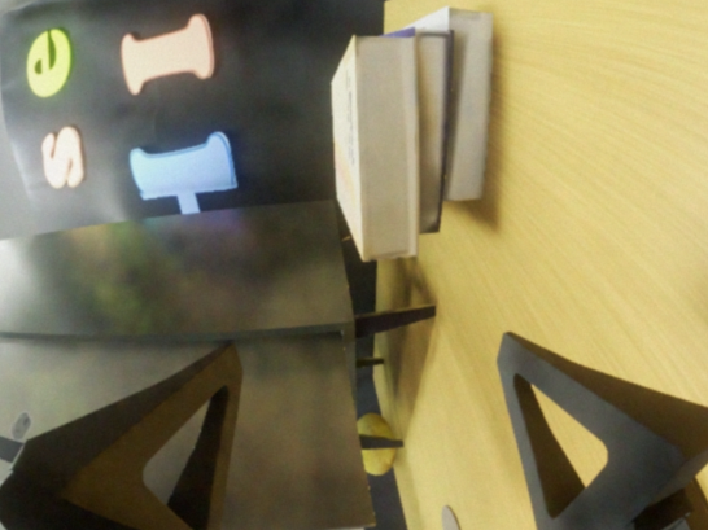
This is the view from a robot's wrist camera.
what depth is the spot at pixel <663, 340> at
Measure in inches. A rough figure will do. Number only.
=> 5
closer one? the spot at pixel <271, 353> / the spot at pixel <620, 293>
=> spot at pixel <620, 293>
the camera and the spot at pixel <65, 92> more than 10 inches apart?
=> yes
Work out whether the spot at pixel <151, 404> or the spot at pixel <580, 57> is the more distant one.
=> spot at pixel <580, 57>
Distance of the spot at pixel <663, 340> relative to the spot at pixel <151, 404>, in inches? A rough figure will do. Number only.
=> 8
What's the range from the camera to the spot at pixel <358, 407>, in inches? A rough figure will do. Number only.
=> 55
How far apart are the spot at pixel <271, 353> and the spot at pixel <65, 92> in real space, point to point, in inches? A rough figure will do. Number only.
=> 43
